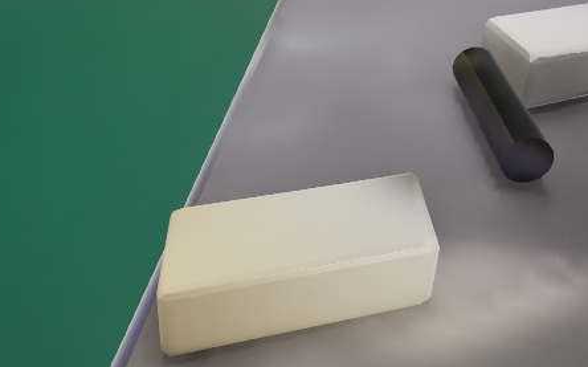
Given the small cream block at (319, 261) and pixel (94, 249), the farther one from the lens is pixel (94, 249).
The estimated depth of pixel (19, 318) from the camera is 17.3 centimetres.
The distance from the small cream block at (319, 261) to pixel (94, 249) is 8.5 centimetres.
